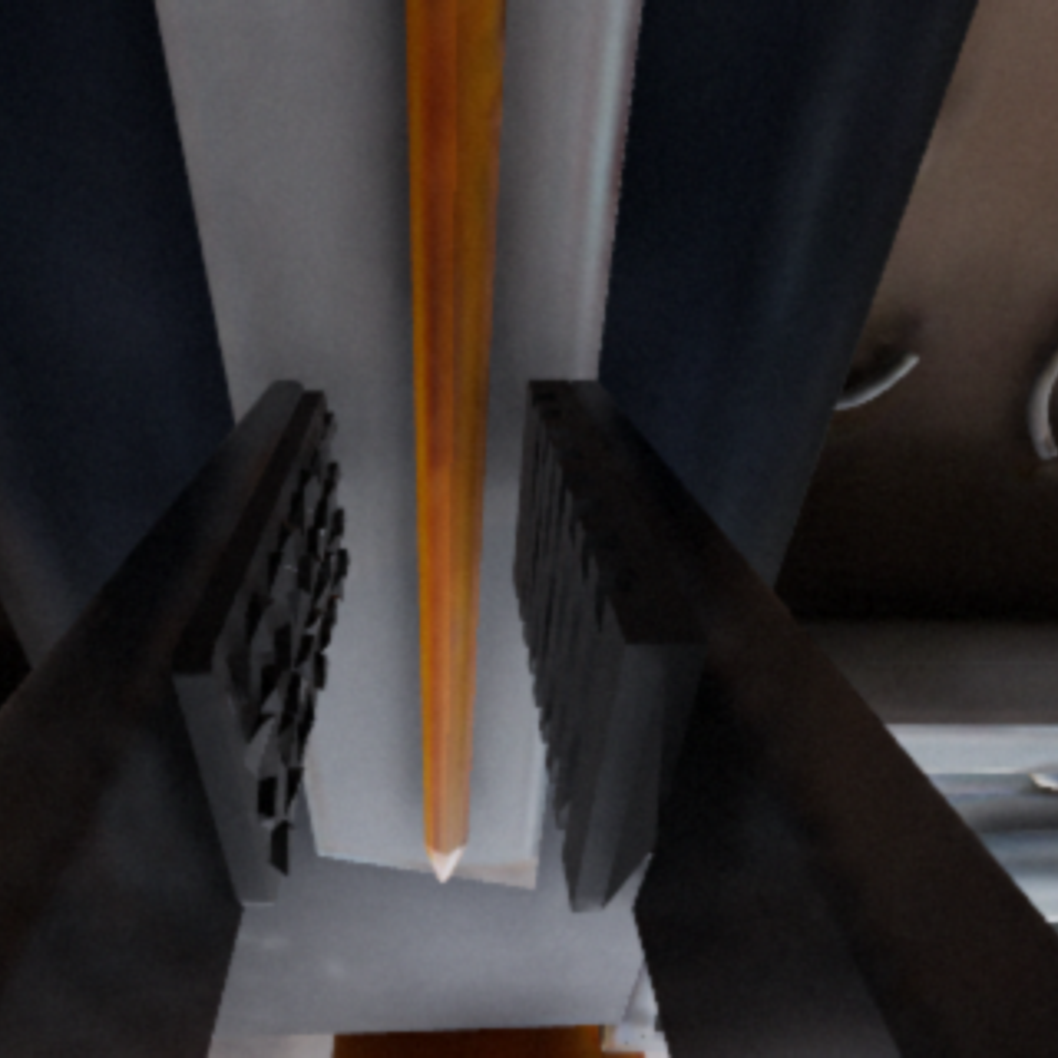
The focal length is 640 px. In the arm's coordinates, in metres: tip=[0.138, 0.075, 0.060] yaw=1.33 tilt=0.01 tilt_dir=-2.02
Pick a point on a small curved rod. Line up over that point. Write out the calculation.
Small curved rod: at (1039, 395)
Where the gripper would land: (436, 462)
Error right in the picture ≈ 0.110 m
Error up in the picture ≈ -0.008 m (measured in the arm's xy plane; from this camera angle, the point appears above the landing spot)
Picture right, in the arm's axes = (cos(yaw), sin(yaw)) = (cos(1.33), sin(1.33)) = (0.238, 0.971)
Picture up, in the arm's axes = (-sin(yaw), cos(yaw)) = (-0.971, 0.238)
Move = error right × picture right + error up × picture up = 0.110 × (0.238, 0.971) + (-0.008) × (-0.971, 0.238) = (0.034, 0.105) m
New position = tip + move = (0.138, 0.075) + (0.034, 0.105) = (0.172, 0.180) m
Length of the move = √(0.034² + 0.105²) = 0.110 m
Lined up before moving (within 0.02 m)? 0.110 ≥ 0.02, so no
